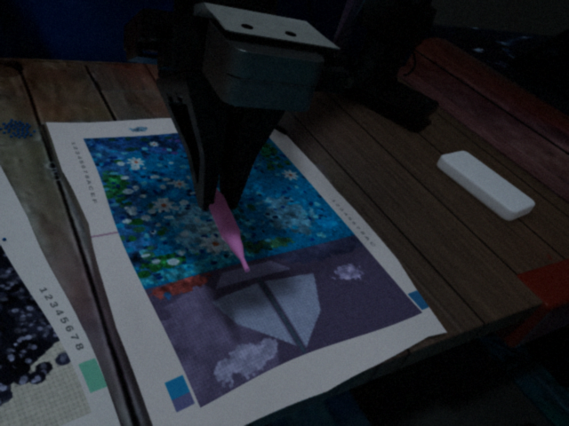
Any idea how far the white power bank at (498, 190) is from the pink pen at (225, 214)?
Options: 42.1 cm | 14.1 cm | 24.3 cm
42.1 cm
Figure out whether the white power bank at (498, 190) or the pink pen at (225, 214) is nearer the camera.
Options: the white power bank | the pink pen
the pink pen
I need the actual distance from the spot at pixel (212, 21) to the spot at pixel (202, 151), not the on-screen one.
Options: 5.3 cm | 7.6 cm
7.6 cm
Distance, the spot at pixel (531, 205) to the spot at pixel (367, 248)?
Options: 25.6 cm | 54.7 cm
25.6 cm
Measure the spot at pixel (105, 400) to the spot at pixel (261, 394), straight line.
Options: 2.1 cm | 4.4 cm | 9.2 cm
9.2 cm
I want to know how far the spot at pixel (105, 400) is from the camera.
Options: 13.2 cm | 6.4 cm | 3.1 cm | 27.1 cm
27.1 cm
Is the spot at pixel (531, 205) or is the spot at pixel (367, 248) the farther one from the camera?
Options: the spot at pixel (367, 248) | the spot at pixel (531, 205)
the spot at pixel (531, 205)
